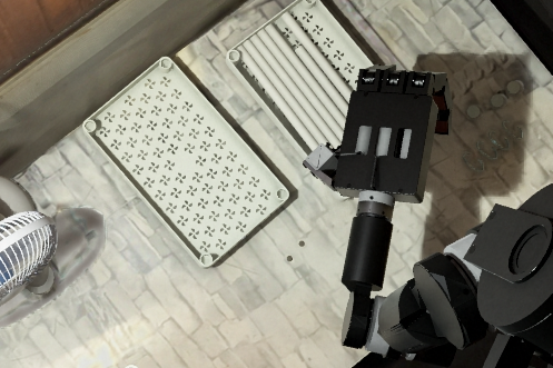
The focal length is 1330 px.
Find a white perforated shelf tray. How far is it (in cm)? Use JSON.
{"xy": [223, 133], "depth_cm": 183.8}
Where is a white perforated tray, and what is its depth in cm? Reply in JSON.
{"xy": [363, 62], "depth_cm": 186.7}
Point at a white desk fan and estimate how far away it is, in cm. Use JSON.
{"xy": [11, 247], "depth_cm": 155.7}
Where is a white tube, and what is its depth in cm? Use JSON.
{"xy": [247, 58], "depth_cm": 184.8}
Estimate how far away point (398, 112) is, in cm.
166.3
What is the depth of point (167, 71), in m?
1.845
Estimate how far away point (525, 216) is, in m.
0.990
